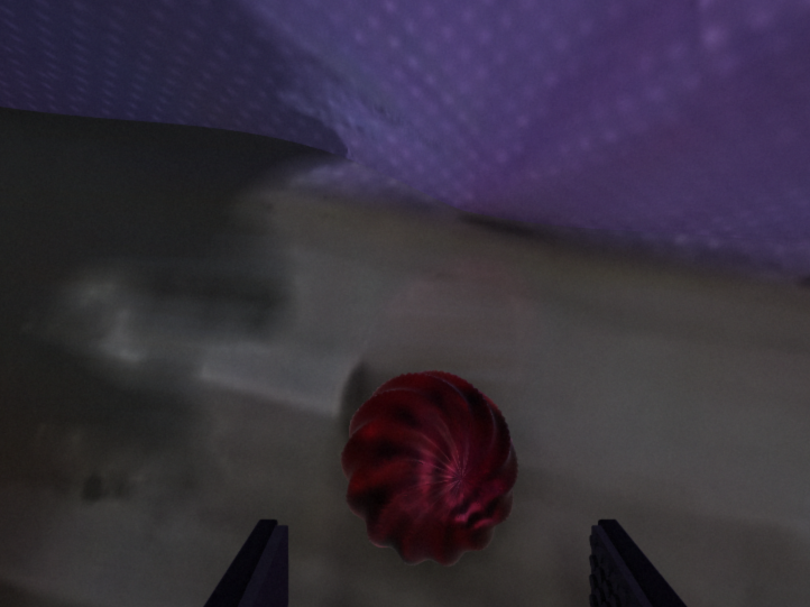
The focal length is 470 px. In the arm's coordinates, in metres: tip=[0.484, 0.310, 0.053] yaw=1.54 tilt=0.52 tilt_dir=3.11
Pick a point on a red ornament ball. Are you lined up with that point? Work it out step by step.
Red ornament ball: at (421, 428)
Where the gripper would land: (434, 529)
Gap right in the picture: about -0.004 m
Gap up in the picture: about 0.026 m
Picture right, in the arm's axes = (cos(yaw), sin(yaw)) = (cos(1.54), sin(1.54)) = (0.031, 1.000)
Picture up, in the arm's axes = (-sin(yaw), cos(yaw)) = (-1.000, 0.031)
Move = gap right * picture right + gap up * picture up = -0.004 * (0.031, 1.000) + 0.026 * (-1.000, 0.031) = (-0.026, -0.003) m
Goal = tip + move = (0.484, 0.310) + (-0.026, -0.003) = (0.458, 0.307) m
Length of the move = sqrt((-0.026)^2 + (-0.003)^2) = 0.026 m
Lined up (within 0.02 m)? 0.026 >= 0.02, so no
